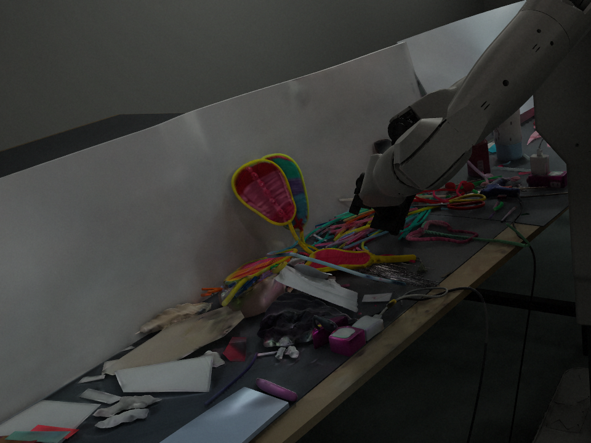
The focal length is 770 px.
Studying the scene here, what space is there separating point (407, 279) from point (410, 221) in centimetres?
40.0

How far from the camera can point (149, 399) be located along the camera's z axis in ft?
4.484

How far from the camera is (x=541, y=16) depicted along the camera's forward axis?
1.308 metres

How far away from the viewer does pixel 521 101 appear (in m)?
1.297

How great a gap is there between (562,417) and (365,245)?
668mm

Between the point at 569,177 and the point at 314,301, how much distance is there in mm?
613

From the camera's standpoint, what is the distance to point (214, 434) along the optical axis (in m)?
1.223

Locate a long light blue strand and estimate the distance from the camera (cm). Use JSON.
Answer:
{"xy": [297, 255], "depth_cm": 163.2}

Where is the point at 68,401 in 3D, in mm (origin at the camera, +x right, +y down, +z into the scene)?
(-425, 337, 1427)

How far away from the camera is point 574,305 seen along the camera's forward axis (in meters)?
2.660

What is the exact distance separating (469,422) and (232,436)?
1410 millimetres

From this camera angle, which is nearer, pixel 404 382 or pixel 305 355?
pixel 305 355

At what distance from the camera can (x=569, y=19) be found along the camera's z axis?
131.1cm

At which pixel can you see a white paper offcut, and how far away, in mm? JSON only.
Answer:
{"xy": [127, 378], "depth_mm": 1446}

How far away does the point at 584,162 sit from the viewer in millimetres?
1630

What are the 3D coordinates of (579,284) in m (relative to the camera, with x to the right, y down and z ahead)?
(0.642, 0.143, 1.740)

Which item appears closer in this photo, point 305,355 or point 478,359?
point 305,355

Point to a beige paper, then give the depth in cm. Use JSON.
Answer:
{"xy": [192, 335], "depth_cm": 156.7}

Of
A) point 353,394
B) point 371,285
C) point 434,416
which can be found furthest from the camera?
point 353,394

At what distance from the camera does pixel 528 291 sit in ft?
10.600
